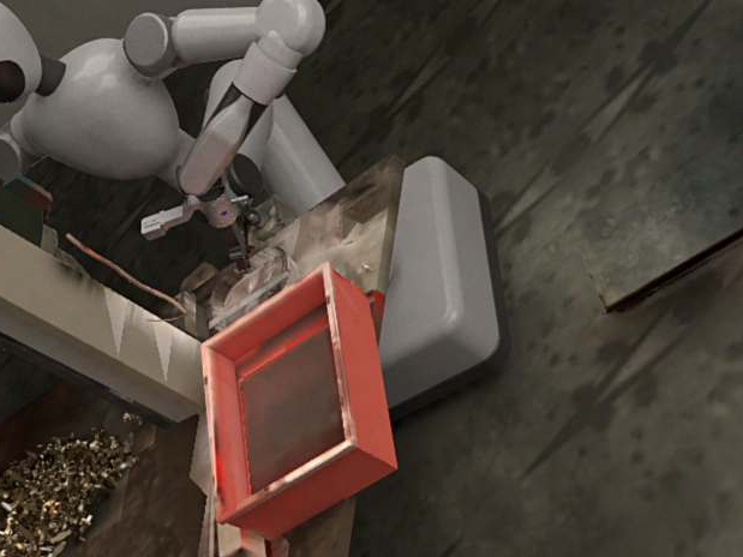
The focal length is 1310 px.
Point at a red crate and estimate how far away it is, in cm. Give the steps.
Pixel: (313, 455)
Edges: (273, 296), (311, 517)
Size in the image = sqrt((311 - 273)^2 + (517 - 296)^2) = 224 px
True size ≈ 41.7 cm
Depth = focal length * true size / size in the image = 1310 * 41.7 / 224 = 243.9 cm
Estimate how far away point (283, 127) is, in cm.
310.4
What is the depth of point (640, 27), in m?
3.559
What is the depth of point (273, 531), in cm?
228.8
